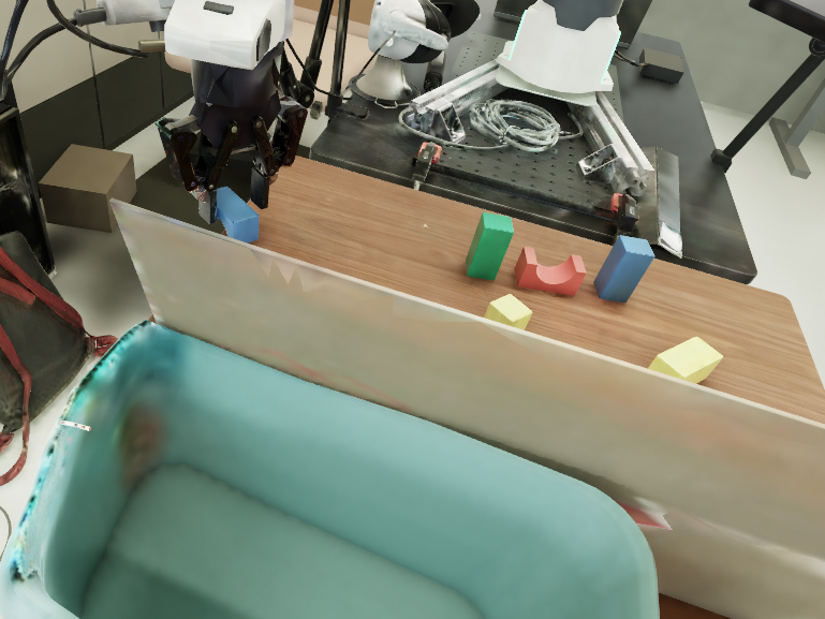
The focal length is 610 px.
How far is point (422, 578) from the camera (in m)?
0.515
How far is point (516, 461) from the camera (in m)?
0.415
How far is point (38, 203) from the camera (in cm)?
147.7
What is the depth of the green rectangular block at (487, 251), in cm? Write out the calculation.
Physical size ≈ 6.4 cm
Opposite edges: (478, 277), (500, 215)
Apparent size = √((500 - 478)² + (277 - 215)²) = 66 px
Depth = focal length × physical size / apparent size = 610 × 6.4 / 66 = 59.2 cm
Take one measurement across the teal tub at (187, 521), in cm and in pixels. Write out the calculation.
Physical size ≈ 39.5 cm
Opposite edges: (8, 538), (645, 538)
Apparent size = 645 - 8 = 637 px
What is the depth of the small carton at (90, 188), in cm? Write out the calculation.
Physical size ≈ 28.4 cm
Opposite edges: (40, 180), (133, 195)
Apparent size = √((133 - 40)² + (195 - 180)²) = 94 px
Depth = focal length × physical size / apparent size = 610 × 28.4 / 94 = 184.3 cm
